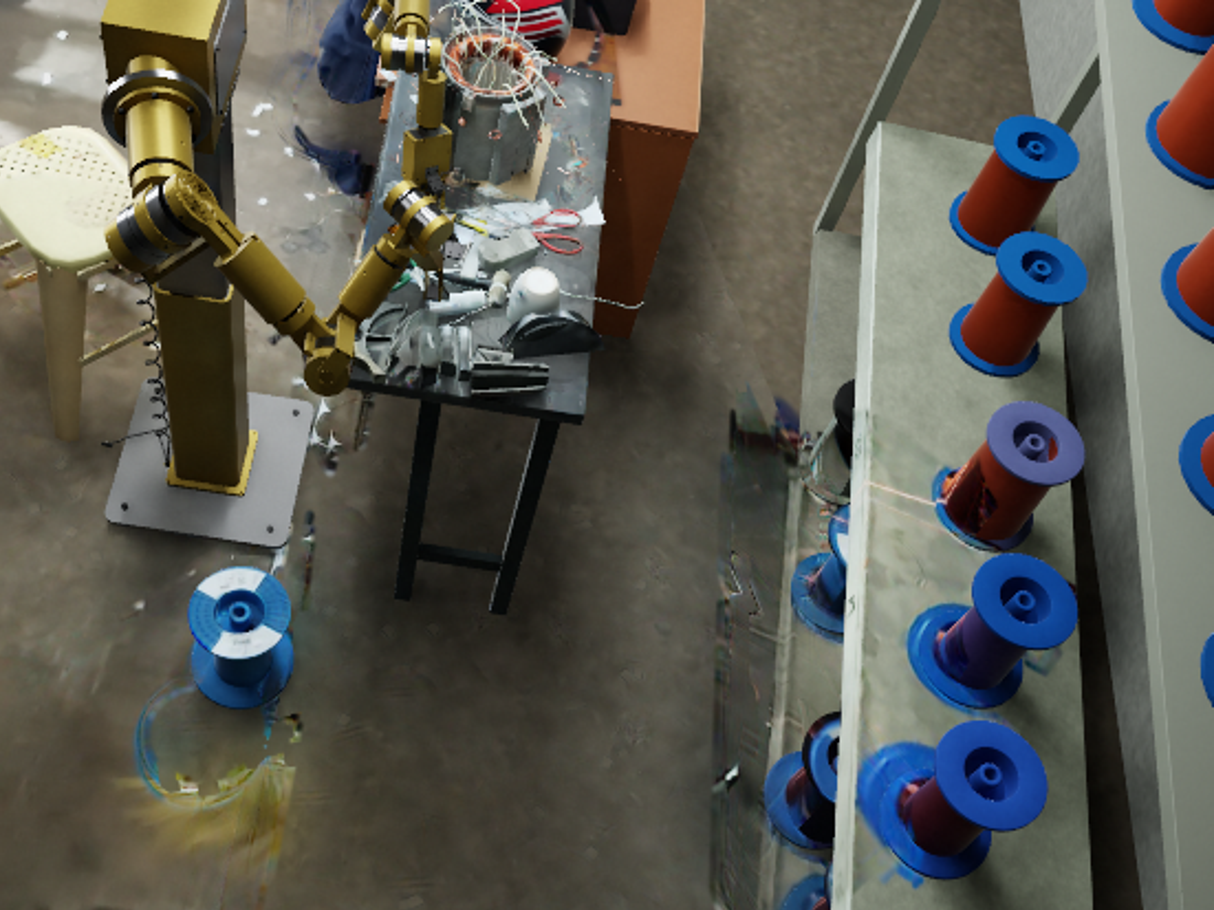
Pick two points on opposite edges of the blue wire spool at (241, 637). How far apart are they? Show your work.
Real size: about 19.2 cm
Opposite edges: (196, 640), (286, 635)
Apparent size = sqrt((286 - 196)^2 + (640 - 635)^2) = 90 px
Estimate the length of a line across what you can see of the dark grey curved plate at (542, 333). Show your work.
Real size: about 17.8 cm
Opposite edges: (500, 337), (592, 329)
Apparent size = sqrt((592 - 500)^2 + (337 - 329)^2) = 92 px
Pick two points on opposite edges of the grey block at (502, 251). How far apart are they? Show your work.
Real size: about 12.9 cm
Opposite edges: (478, 259), (537, 241)
Apparent size = sqrt((537 - 478)^2 + (259 - 241)^2) = 62 px
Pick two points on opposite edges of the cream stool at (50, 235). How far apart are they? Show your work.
Real size: about 67.1 cm
Opposite edges: (35, 134), (79, 416)
Apparent size = sqrt((79 - 35)^2 + (416 - 134)^2) = 285 px
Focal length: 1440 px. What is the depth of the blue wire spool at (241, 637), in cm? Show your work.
Depth = focal length * real size / apparent size = 1440 * 19.2 / 90 = 307.2 cm
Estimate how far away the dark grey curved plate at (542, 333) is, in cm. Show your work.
Depth = focal length * real size / apparent size = 1440 * 17.8 / 92 = 278.6 cm
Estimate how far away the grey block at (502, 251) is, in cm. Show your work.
Depth = focal length * real size / apparent size = 1440 * 12.9 / 62 = 299.6 cm
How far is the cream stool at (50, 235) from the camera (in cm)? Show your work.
Depth = focal length * real size / apparent size = 1440 * 67.1 / 285 = 339.0 cm
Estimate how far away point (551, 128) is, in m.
3.113
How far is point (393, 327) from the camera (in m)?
2.754
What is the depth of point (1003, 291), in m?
3.353
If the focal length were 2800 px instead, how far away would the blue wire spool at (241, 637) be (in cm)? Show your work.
Depth = focal length * real size / apparent size = 2800 * 19.2 / 90 = 597.3 cm
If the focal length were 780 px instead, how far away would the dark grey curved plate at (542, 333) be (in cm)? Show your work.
Depth = focal length * real size / apparent size = 780 * 17.8 / 92 = 150.9 cm
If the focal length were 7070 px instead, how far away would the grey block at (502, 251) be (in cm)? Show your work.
Depth = focal length * real size / apparent size = 7070 * 12.9 / 62 = 1471.0 cm
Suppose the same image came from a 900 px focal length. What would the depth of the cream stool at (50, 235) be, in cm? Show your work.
Depth = focal length * real size / apparent size = 900 * 67.1 / 285 = 211.9 cm
